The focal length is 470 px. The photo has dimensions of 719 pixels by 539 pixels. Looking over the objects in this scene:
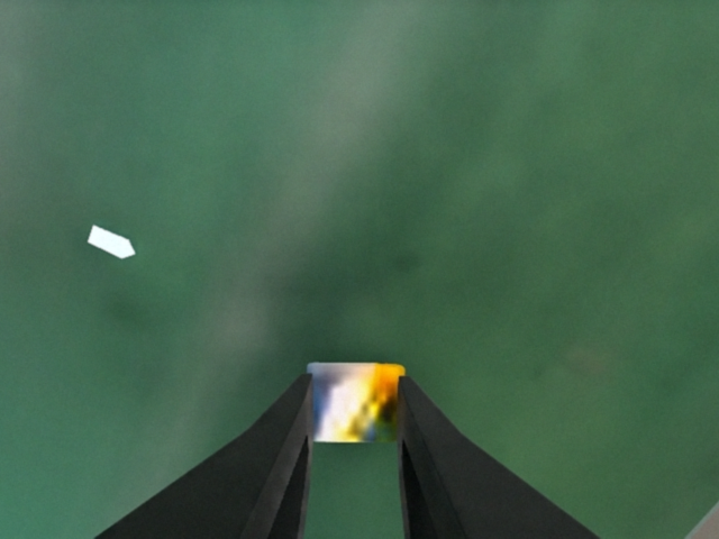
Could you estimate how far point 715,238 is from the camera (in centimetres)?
13.2

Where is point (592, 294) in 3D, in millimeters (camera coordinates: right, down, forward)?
(67, 7, 137)

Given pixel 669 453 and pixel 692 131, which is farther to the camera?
pixel 669 453

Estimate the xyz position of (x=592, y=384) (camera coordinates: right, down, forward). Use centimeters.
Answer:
(7.1, 3.5, 14.6)

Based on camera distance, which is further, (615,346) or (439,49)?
(615,346)

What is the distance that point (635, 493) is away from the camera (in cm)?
15.8

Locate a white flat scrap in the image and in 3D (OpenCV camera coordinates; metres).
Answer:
(109, 239), at (-0.069, -0.008, 0.128)

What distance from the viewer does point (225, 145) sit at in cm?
12.3

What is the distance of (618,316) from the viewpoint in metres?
0.139

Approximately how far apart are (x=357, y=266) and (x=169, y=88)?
6.8 centimetres

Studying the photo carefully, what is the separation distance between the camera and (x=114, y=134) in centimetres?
12.2

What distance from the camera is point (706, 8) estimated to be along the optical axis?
115mm

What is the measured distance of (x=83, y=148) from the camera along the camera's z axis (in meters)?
0.123

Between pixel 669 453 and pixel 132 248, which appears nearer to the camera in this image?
pixel 132 248

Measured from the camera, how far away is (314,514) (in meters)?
0.160

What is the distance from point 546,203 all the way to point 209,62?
96mm

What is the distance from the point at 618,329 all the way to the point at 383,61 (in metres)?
0.101

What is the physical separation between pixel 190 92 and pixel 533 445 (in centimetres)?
14.6
